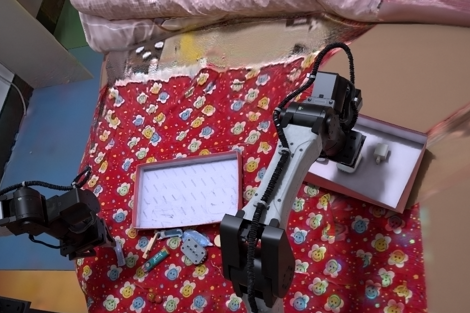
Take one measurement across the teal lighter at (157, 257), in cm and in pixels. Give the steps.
Actual size ≈ 8.2 cm
Endpoints: (142, 270), (168, 249)
Apparent size = √((168 - 142)² + (270 - 249)²) = 33 px
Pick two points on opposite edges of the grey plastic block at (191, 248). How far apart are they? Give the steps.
Actual size ≈ 6.9 cm
Endpoints: (184, 241), (203, 260)
Apparent size = √((203 - 184)² + (260 - 241)²) = 27 px
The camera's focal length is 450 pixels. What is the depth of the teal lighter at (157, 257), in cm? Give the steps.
Depth = focal length × actual size / apparent size = 450 × 8.2 / 33 = 111.8 cm
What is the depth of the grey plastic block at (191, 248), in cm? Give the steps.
Depth = focal length × actual size / apparent size = 450 × 6.9 / 27 = 115.0 cm
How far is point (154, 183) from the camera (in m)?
1.187
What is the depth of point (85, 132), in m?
2.081
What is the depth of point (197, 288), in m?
1.060
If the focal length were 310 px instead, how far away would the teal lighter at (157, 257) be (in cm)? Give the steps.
Depth = focal length × actual size / apparent size = 310 × 8.2 / 33 = 77.0 cm
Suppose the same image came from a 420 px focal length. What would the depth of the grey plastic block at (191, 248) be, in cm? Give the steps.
Depth = focal length × actual size / apparent size = 420 × 6.9 / 27 = 107.3 cm
